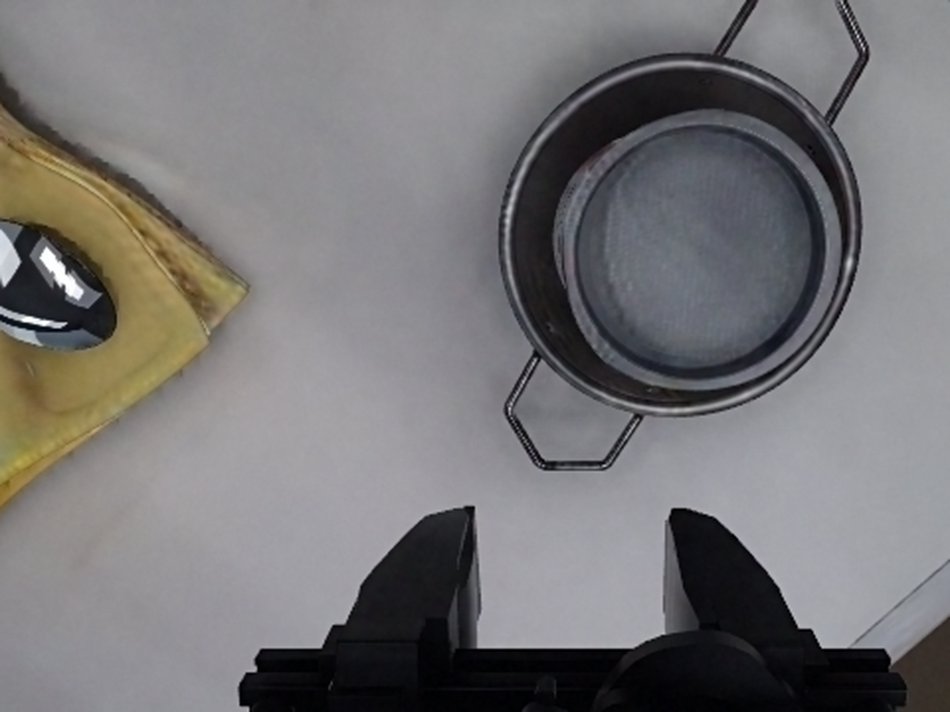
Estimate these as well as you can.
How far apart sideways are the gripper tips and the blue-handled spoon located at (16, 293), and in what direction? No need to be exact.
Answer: 6in left.
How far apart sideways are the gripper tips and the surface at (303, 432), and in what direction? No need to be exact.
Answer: 3in left.
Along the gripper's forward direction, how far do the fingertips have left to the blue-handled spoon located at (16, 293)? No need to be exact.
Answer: Around 3in.
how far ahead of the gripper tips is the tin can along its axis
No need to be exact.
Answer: Around 2in.
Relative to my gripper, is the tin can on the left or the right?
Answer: Right.
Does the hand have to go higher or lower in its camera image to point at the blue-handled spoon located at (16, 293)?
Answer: Up.
